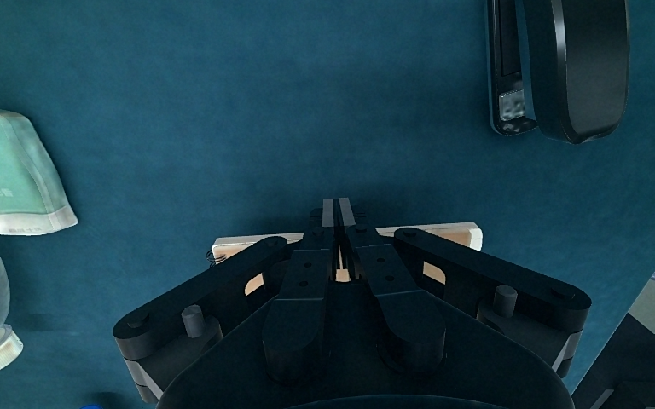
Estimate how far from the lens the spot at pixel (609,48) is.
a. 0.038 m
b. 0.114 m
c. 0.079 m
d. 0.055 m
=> b
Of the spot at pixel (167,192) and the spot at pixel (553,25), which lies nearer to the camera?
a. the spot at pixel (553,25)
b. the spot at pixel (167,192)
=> a
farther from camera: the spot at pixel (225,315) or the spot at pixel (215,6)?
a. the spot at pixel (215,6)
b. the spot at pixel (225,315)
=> a
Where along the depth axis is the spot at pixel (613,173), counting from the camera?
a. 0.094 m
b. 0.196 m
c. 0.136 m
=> b
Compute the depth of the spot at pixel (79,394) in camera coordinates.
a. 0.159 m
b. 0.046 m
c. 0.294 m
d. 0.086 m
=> c
